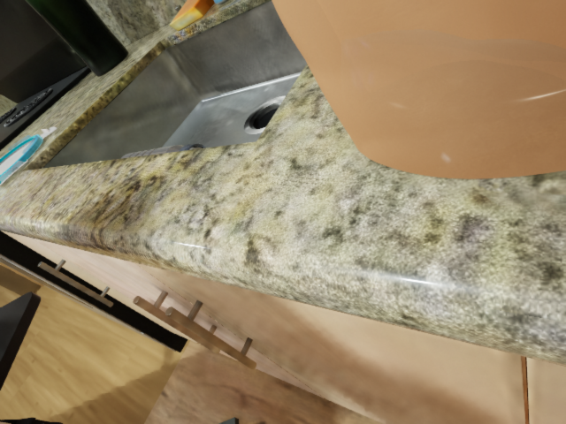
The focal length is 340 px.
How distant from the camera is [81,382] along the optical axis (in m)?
1.442

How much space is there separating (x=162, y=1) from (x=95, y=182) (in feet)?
2.216

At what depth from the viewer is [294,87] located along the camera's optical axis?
0.256 metres

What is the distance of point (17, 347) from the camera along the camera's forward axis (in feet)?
1.505

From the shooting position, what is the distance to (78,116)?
623 millimetres

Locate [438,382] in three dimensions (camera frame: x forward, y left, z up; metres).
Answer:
(0.291, -0.133, -0.147)

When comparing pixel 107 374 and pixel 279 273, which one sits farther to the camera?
pixel 107 374

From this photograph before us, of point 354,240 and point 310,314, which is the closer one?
point 354,240

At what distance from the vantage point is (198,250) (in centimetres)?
18.6

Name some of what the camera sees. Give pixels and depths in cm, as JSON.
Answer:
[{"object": "orange sponge", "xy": [191, 13], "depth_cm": 65.8}, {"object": "dark green bottle", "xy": [95, 34], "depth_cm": 75.9}]

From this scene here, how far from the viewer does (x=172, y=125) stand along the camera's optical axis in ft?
2.521

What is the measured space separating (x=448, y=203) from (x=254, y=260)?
0.284ft

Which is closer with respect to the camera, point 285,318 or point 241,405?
point 285,318

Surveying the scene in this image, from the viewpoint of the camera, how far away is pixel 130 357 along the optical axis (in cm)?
139.7

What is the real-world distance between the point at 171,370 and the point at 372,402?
0.942m

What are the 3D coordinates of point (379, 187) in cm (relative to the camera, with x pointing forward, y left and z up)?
(14.8, -4.2, 1.1)

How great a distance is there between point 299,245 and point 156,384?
4.391 ft

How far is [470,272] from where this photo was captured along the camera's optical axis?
0.348ft
